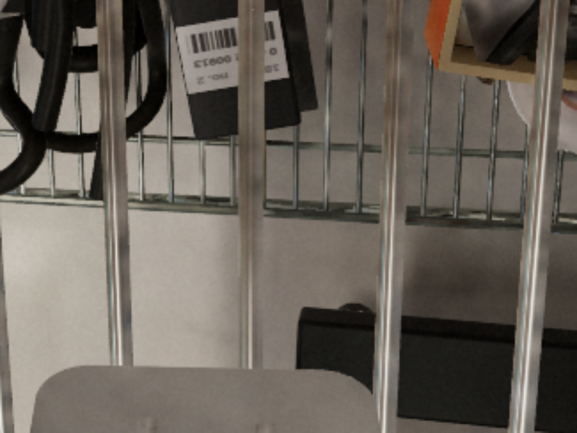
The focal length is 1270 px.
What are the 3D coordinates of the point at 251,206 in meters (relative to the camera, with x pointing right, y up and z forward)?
(-0.005, 0.001, 0.182)

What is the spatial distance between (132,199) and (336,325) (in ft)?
0.542

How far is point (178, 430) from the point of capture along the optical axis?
0.134m

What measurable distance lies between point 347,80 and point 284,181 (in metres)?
0.087

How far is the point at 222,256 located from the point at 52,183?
0.553 ft

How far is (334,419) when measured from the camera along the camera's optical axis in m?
0.137

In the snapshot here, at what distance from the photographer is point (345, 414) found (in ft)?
0.454

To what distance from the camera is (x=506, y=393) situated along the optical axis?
87.4 cm

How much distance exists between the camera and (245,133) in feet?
0.584

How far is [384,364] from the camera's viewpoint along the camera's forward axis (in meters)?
0.188

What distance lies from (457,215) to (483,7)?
11.60 inches

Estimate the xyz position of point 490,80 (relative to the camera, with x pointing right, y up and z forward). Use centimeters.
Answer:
(8.4, 5.7, 53.6)

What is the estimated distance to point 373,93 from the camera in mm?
891

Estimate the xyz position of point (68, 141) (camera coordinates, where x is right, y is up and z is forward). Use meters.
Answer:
(-0.134, 0.046, 0.767)

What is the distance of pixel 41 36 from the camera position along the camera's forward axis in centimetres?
65.2

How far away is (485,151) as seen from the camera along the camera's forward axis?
0.787m
